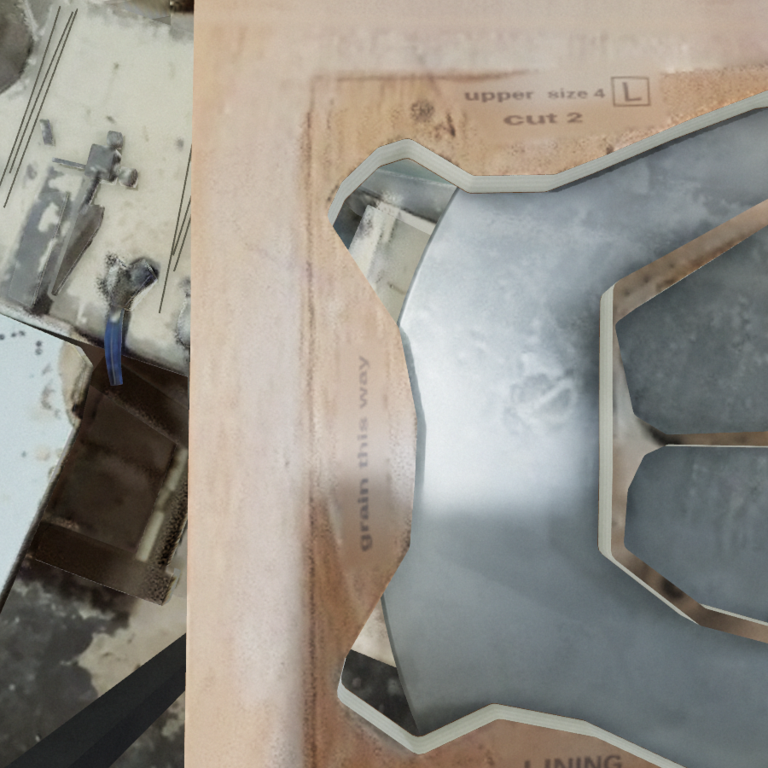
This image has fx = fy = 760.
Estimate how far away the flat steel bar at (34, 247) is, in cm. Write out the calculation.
Actual size ≈ 9.6 cm
Endpoints: (18, 301), (52, 192)
Size in the image = √((52 − 18)² + (301 − 192)²) = 114 px
Depth = focal length × actual size / size in the image = 760 × 9.6 / 114 = 64.0 cm
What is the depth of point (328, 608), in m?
0.189
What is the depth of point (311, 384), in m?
0.191
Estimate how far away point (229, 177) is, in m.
0.194
